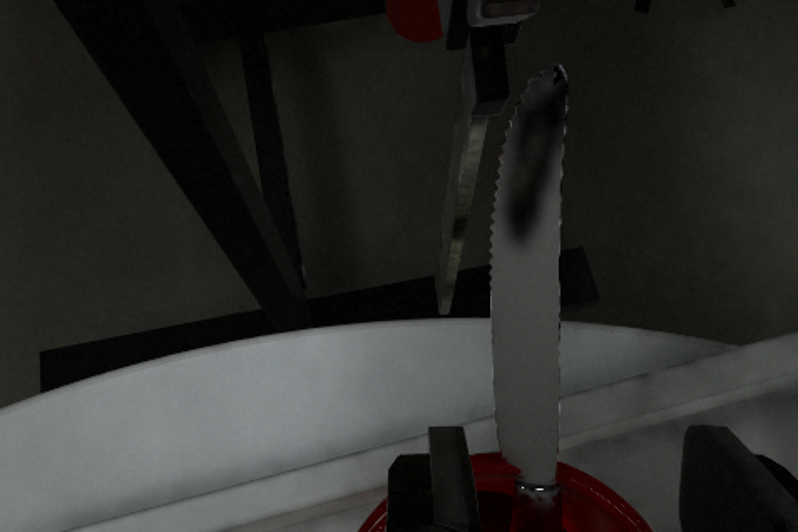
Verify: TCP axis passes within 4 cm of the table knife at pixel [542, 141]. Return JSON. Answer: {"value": false}
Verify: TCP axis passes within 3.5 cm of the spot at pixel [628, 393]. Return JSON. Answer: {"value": false}
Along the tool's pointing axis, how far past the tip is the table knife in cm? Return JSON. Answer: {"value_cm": 3.3}
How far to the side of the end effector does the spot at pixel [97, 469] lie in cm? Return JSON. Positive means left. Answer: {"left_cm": 13.5}
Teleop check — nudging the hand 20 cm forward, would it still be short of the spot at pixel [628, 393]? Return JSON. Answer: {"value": false}
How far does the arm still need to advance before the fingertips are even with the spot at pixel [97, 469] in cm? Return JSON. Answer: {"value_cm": 13.4}
